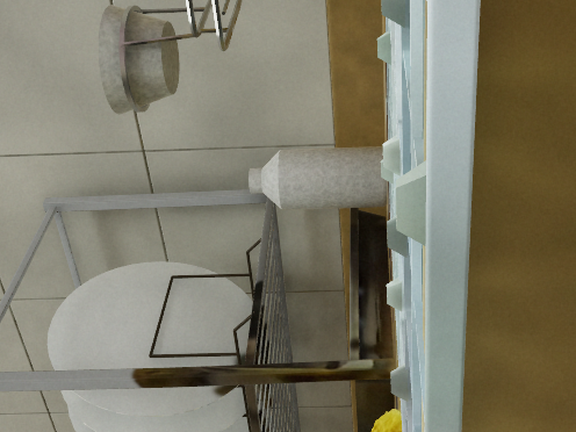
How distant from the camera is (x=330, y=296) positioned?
953 millimetres

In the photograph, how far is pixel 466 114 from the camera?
90 mm

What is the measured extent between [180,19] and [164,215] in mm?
234

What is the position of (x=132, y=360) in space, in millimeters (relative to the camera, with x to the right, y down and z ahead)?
(-135, 126, 733)

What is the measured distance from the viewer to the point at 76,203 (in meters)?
0.852

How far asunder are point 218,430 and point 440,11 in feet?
2.323

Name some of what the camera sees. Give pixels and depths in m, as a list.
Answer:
- white bottle (294, 173): 0.746 m
- metal dish rack (336, 368): 0.628 m

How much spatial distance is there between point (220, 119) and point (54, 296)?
12.79 inches

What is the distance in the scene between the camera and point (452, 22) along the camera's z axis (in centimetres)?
8.4

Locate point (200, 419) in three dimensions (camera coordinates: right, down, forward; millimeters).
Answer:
(-78, 183, 753)

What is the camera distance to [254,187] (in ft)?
2.523

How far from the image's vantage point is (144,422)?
2.440 ft

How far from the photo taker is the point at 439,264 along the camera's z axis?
0.103 meters

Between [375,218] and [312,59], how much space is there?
0.169 m

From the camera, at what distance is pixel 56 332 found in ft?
2.529
